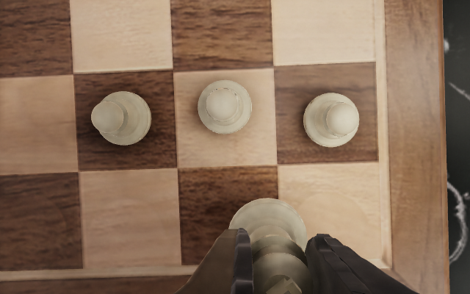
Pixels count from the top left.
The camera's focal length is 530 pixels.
[request] If I'm looking through this camera, how far away is the white pawn at 223,97? Answer in cm. Just the number.
[reply] 14
